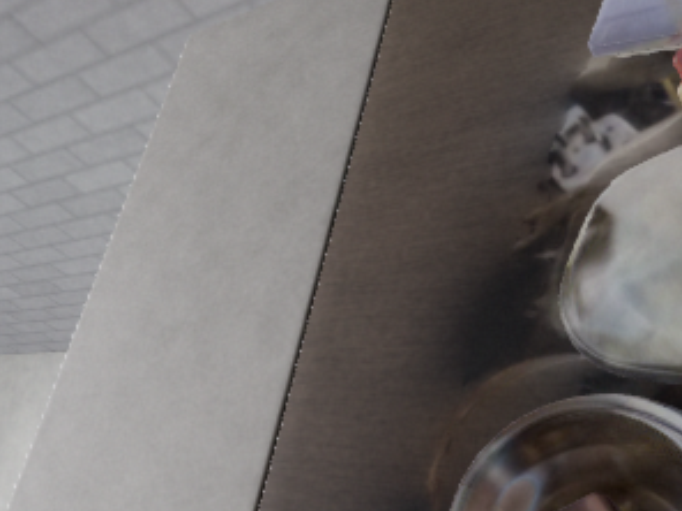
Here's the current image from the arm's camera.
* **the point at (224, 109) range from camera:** 90 centimetres
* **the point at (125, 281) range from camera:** 83 centimetres
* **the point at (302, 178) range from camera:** 76 centimetres
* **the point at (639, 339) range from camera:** 42 centimetres
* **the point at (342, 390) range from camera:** 60 centimetres
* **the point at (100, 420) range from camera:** 73 centimetres
